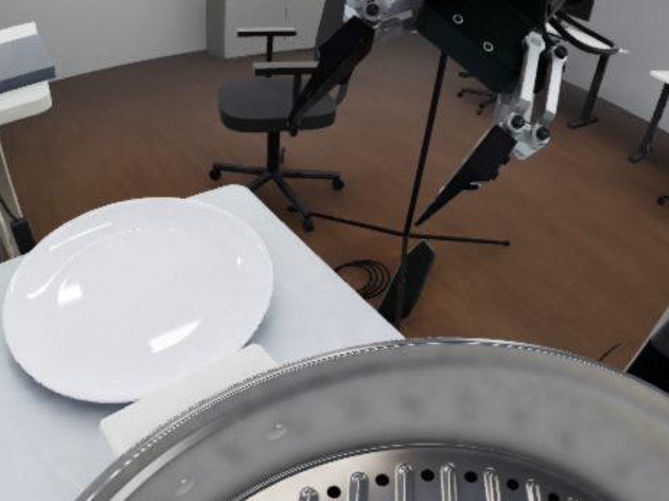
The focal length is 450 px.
1. How far from the spot at pixel (532, 261) is the white plate seen at (116, 308) in inches? Roughly is fine.
Around 69 in, point to point.
2. Let me check the distance from the spot at pixel (501, 143) to the spot at pixel (564, 385). In inches, please. Roughly is fine.
The distance is about 4 in.
3. Estimate the distance between the camera and the white plate seen at (116, 308). In inches, please. Roughly is fine.
17 in, roughly.
4. The spot at pixel (267, 220) further away than the spot at pixel (564, 385)? Answer yes or no.
Yes
5. Please identify which of the spot at pixel (441, 210) and the spot at pixel (626, 454) is nearest the camera.
Pretty sure it's the spot at pixel (626, 454).
6. How far does the camera sit from the spot at pixel (501, 143) in inches? Roughly is fine.
About 7 in from the camera.
